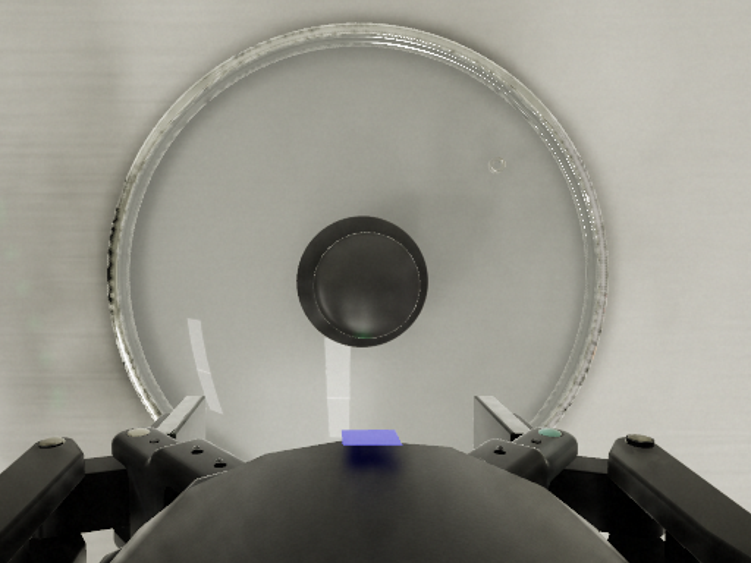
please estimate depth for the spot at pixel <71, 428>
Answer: 28.3 centimeters
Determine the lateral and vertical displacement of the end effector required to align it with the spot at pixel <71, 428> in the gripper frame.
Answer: Left: 13.3 centimeters, down: 3.5 centimeters
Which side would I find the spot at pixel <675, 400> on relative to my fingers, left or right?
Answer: Right
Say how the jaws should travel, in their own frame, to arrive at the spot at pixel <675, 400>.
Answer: Right: 17.5 centimeters, down: 2.1 centimeters, forward: 9.1 centimeters
